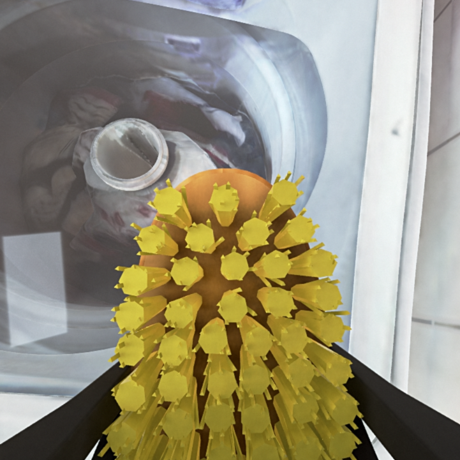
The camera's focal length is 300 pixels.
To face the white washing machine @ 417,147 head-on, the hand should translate 159mm right and 56mm up.
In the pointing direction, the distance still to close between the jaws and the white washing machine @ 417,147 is 172mm.
